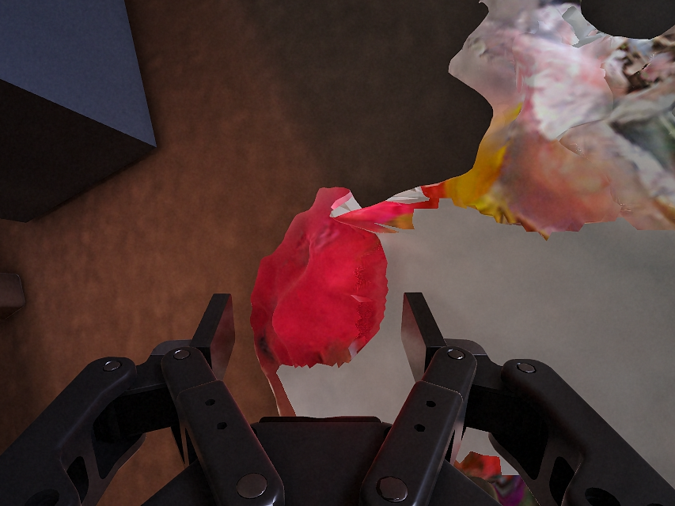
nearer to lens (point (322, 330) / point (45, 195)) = point (322, 330)
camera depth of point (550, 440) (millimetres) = 112
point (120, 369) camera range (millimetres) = 121
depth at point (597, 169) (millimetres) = 108
